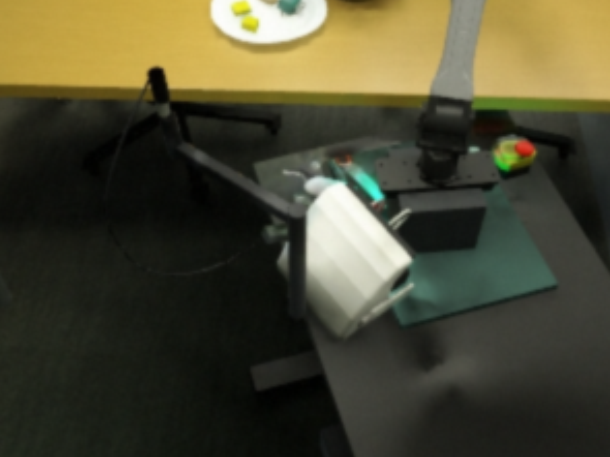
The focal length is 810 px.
> Along the viewing direction, how far away is the white plate at pixel 271,27? In m, please.
Approx. 1.57 m.
> From the camera, how far is point 505,131? In m, please.
Approx. 1.60 m.
> Depth of point 517,69 from the viewer? In m, please.
Approx. 1.51 m.
> is the camera less than 2 m away from point 307,302
Yep.
> Not the pixel distance, the real one: how far is point 505,131 from the white plate at pixel 271,27? In m, please.
Approx. 0.50 m.
> What's the depth of point 276,360 in this frame? In m, please.
Approx. 2.00 m.
> Find the real distance, not the image one, between point 517,69 and point 307,302. In m, please.
Approx. 0.60 m.
